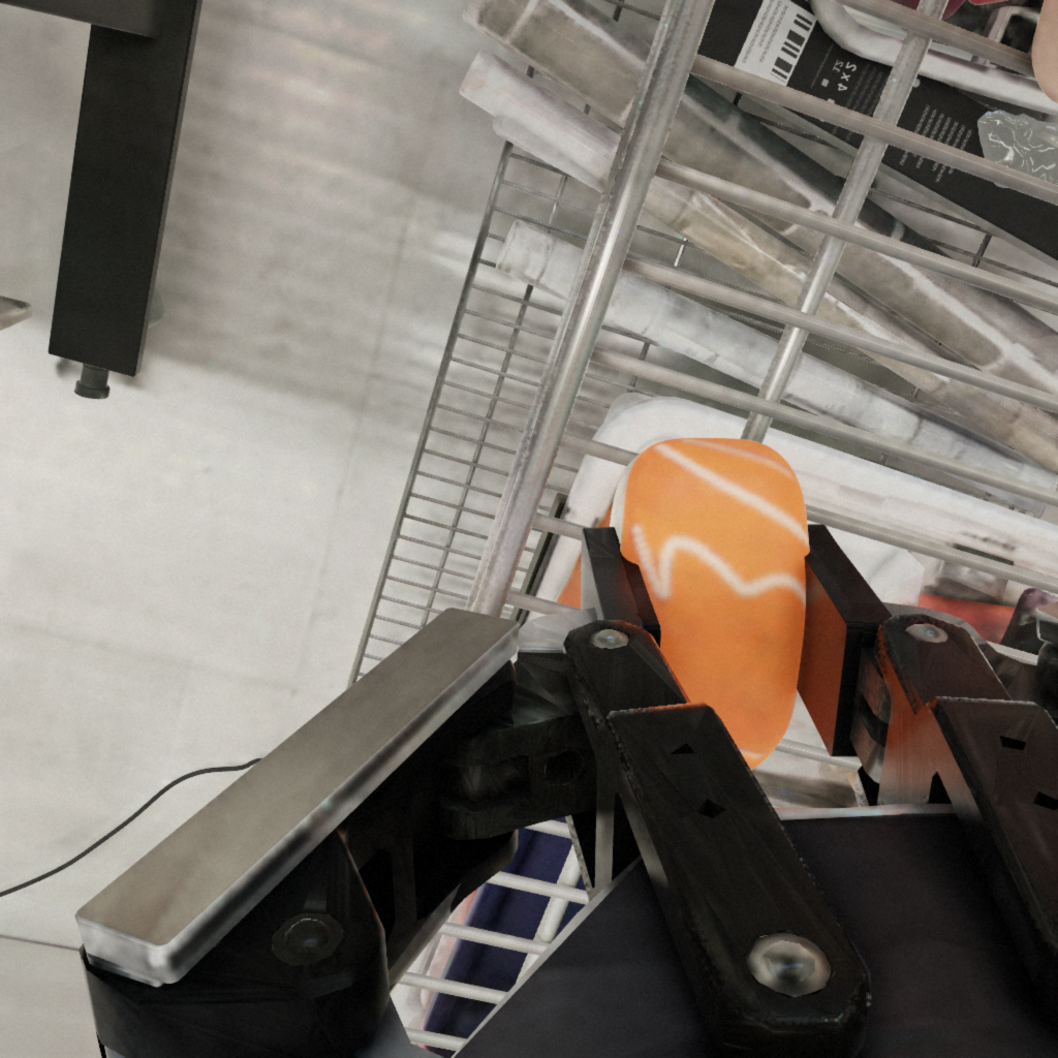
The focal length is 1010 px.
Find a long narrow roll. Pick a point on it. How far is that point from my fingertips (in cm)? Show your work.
Where the fingertips would meet: at (698, 580), depth ≈ 17.3 cm
Long narrow roll: at (579, 149), depth ≈ 71.1 cm
Forward = object depth - fingertip depth = 71.1 - 17.3 = 53.8 cm
Right of the fingertips ≈ 0.6 cm
Down from the fingertips ≈ -27.6 cm
Straight-line distance = sqrt(forward^2 + right^2 + down^2) = sqrt(53.8^2 + 0.6^2 + (-27.6)^2) = 60.5 cm
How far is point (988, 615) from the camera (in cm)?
69.9
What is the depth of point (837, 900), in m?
0.088
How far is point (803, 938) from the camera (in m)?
0.075
